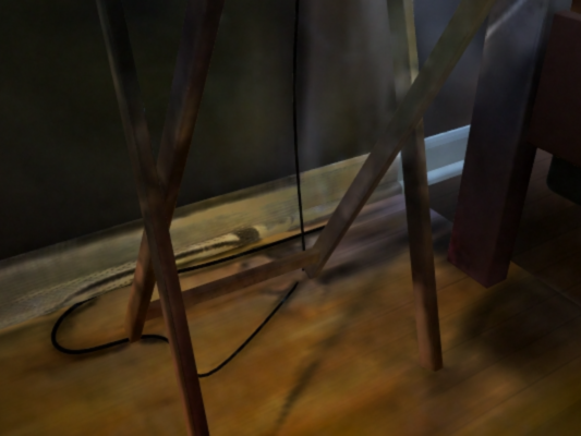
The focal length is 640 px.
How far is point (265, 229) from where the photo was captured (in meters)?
1.188

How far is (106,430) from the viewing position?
2.724ft

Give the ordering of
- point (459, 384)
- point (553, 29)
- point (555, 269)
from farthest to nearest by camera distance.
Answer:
point (555, 269)
point (459, 384)
point (553, 29)

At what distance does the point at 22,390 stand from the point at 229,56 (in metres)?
0.573

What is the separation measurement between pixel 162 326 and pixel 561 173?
0.645 meters

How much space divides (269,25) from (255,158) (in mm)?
231

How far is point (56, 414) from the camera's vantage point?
0.850 meters

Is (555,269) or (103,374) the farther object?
(555,269)

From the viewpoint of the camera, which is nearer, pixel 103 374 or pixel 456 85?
pixel 103 374

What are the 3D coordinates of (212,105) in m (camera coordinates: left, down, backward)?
(0.126, -0.181, -1.028)

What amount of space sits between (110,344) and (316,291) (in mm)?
339

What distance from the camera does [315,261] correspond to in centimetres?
105.4

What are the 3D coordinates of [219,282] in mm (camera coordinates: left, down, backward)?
(108, 99, -976)

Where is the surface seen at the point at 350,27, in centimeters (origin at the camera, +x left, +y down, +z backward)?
(-10.4, -32.9, -110.6)

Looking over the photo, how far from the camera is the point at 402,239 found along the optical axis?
1209mm

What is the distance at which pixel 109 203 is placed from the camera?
3.312 ft

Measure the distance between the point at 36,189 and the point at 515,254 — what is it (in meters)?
0.824

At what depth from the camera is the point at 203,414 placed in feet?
2.415

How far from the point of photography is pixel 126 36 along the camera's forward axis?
2.144 ft

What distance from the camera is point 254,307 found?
1.036 metres

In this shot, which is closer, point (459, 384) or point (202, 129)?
point (459, 384)

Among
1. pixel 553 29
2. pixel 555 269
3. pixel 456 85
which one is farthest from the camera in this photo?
pixel 456 85

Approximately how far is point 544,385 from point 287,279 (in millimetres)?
437
